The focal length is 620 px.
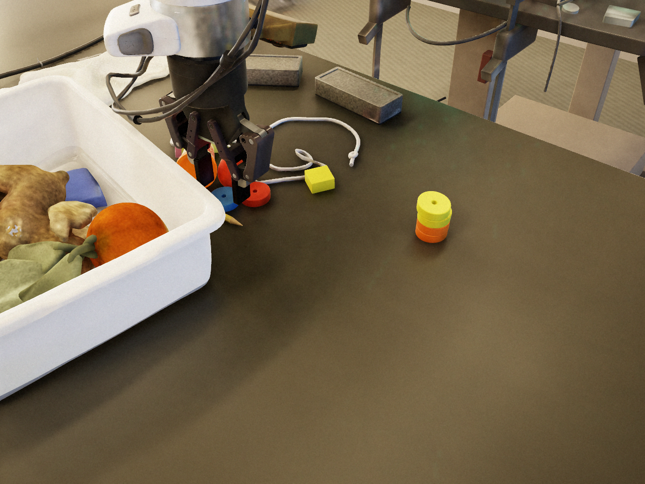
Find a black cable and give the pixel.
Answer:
[45,63]

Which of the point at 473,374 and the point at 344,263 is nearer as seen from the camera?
the point at 473,374

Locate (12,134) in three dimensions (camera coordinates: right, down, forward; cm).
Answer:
(-36.5, -12.7, 73.4)

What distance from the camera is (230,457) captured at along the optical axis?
483mm

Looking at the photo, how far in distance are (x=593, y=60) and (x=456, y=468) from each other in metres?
1.589

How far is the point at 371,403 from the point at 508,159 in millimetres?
406

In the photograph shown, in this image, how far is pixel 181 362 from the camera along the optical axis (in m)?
0.552

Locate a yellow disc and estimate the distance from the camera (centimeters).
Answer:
(434, 211), 64.0 centimeters

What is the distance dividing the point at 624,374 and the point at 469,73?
71.7cm

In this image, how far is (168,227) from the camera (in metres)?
0.661

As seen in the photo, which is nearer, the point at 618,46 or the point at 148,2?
the point at 148,2

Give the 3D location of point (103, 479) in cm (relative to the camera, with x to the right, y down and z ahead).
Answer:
(-16.6, 17.9, 47.1)

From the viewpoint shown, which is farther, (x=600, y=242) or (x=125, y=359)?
(x=600, y=242)

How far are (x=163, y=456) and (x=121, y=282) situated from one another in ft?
0.480

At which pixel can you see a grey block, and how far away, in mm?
[328,86], 882 mm

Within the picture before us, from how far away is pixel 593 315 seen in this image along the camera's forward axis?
588mm

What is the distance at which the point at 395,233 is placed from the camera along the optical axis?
26.76 inches

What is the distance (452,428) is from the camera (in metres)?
0.500

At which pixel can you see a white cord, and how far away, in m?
(351, 155), 0.779 m

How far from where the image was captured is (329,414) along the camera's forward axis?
0.511 meters

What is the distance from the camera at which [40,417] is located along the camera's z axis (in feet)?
1.679
